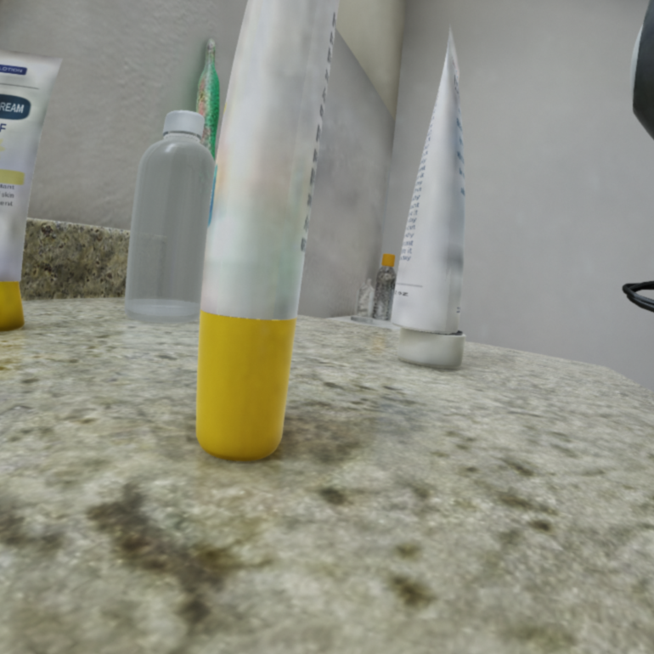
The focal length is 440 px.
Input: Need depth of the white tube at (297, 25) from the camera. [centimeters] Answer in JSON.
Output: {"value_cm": 7.6}
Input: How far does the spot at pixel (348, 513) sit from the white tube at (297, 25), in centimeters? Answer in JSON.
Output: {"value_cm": 9.5}
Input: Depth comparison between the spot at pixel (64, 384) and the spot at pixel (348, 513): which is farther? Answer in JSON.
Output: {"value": "spot at pixel (64, 384)"}
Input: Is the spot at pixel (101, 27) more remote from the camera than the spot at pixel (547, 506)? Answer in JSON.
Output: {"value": true}
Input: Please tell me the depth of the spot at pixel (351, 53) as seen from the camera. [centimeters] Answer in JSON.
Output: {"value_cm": 105.2}
